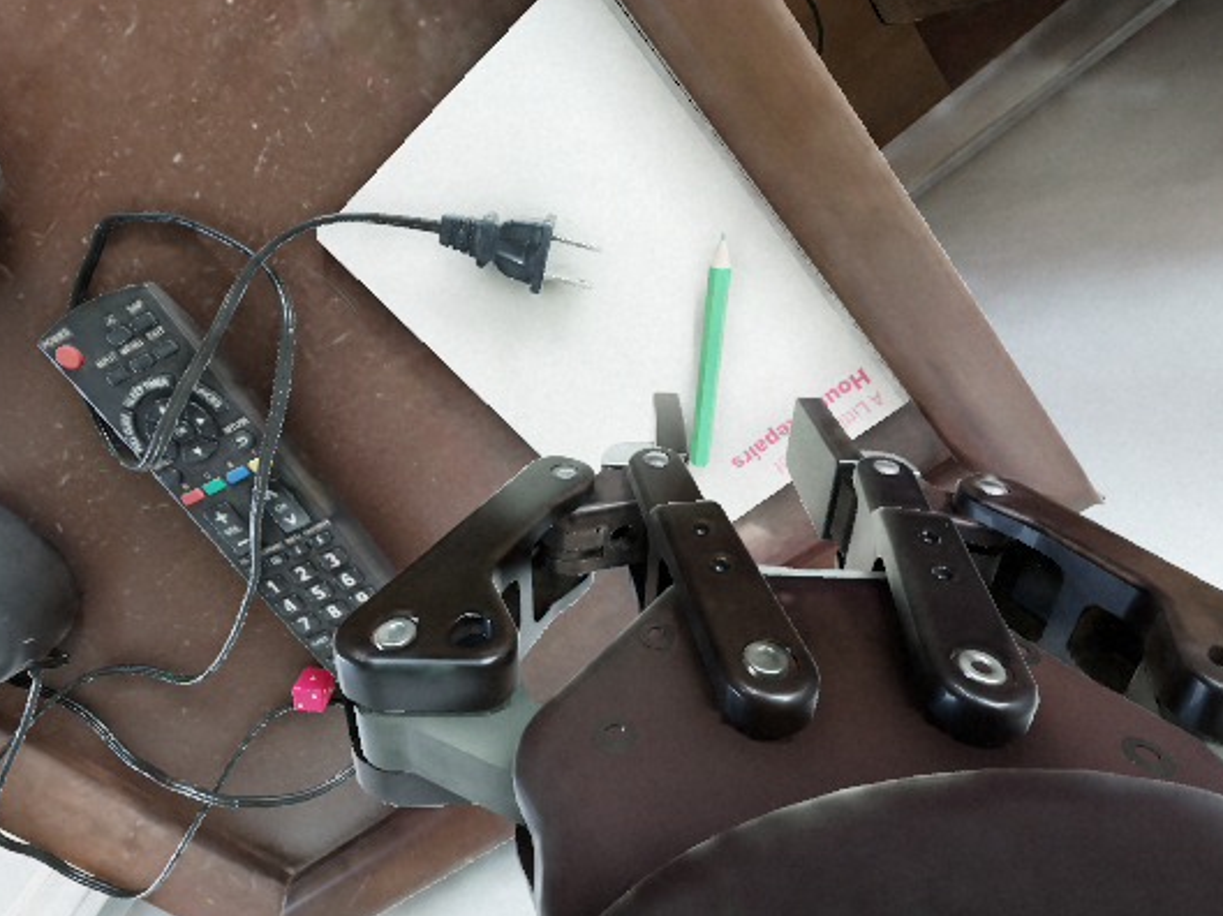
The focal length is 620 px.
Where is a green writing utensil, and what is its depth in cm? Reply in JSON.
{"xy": [701, 459], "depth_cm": 23.9}
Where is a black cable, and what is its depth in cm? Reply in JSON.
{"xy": [532, 237], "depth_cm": 19.8}
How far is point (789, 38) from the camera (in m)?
0.17
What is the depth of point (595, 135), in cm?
20.0
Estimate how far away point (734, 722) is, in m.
0.07
